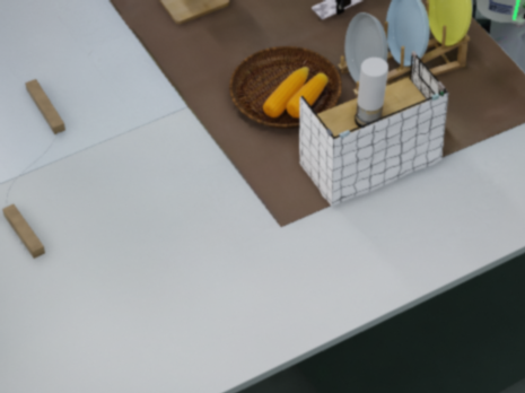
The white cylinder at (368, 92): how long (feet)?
0.4
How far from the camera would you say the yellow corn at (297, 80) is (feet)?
13.3
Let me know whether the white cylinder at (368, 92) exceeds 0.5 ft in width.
No
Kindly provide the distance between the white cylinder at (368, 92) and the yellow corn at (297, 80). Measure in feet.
1.3
